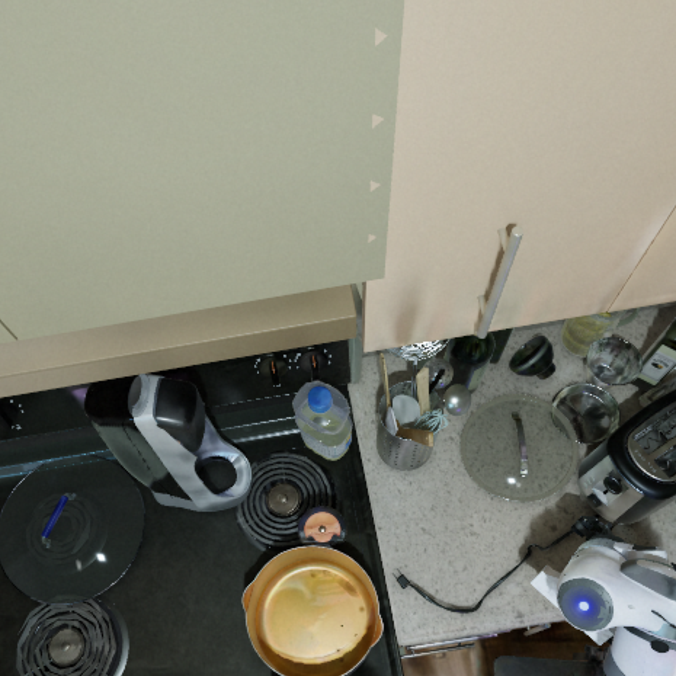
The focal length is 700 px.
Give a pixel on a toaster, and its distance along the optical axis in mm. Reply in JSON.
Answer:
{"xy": [640, 460], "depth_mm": 1241}

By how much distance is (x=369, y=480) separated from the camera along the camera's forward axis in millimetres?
1428

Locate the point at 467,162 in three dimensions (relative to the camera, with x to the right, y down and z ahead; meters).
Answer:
(0.109, -0.148, 0.629)

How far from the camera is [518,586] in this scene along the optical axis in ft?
4.34

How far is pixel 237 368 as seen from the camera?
1251mm

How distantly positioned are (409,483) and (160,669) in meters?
0.60

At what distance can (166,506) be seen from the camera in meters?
1.36

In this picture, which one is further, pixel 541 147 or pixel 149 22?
pixel 541 147

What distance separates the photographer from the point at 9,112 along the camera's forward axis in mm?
492

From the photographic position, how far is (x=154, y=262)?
0.67m

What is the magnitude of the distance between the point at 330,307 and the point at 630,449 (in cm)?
74.9

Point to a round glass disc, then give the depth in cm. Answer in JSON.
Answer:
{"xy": [50, 545], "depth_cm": 126.0}

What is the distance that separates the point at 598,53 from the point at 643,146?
13.4 centimetres

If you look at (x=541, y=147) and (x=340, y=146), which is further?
(x=541, y=147)

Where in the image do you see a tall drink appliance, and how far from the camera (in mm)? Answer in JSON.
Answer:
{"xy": [125, 409], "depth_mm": 1009}

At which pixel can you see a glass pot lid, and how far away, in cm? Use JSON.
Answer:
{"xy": [524, 461], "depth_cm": 137.5}

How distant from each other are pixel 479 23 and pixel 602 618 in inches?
27.93

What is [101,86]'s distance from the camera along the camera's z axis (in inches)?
19.29

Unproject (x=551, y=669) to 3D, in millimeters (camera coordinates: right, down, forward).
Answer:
(409, 635, 1311)

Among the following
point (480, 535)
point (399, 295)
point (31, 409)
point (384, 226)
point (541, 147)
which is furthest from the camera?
point (480, 535)

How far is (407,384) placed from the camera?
1.34 m
